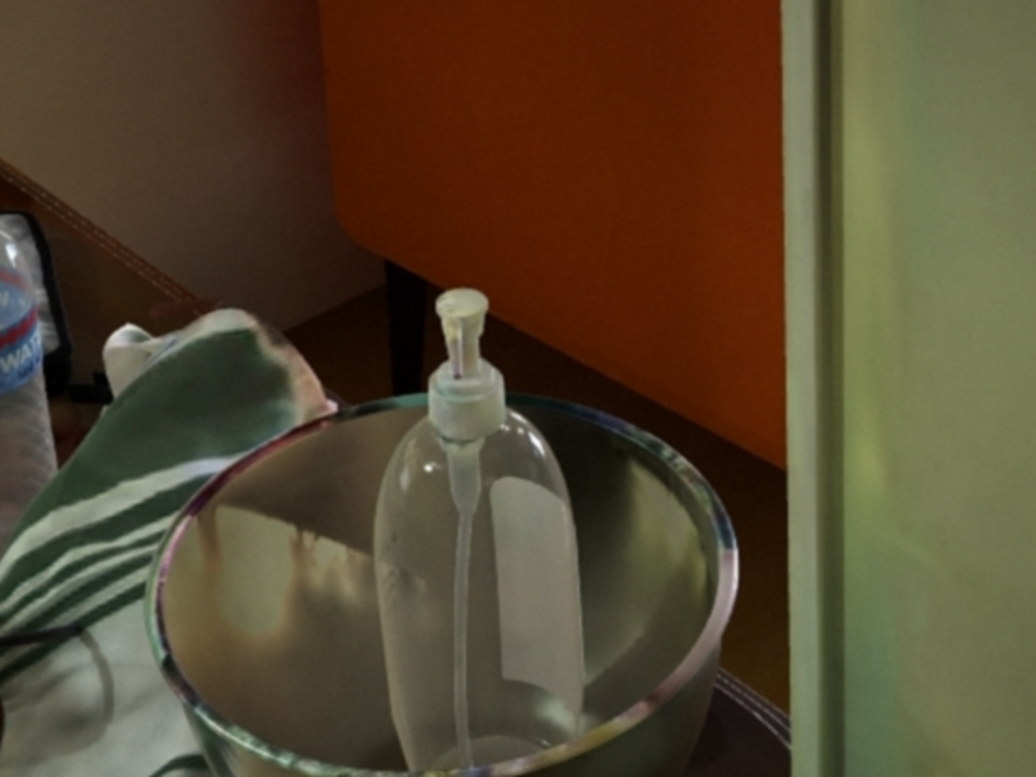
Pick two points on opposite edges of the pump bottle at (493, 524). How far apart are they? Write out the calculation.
True size ≈ 8.3 cm
Edges: (374, 537), (571, 517)
Apparent size = √((571 - 374)² + (537 - 517)²) = 198 px
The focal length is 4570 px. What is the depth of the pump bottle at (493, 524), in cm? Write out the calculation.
Depth = focal length × true size / apparent size = 4570 × 8.3 / 198 = 191.6 cm
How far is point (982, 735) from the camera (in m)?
1.756
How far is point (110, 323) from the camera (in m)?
2.375
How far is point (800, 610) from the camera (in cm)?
180.6
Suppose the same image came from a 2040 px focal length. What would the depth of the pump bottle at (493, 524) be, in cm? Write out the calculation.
Depth = focal length × true size / apparent size = 2040 × 8.3 / 198 = 85.5 cm
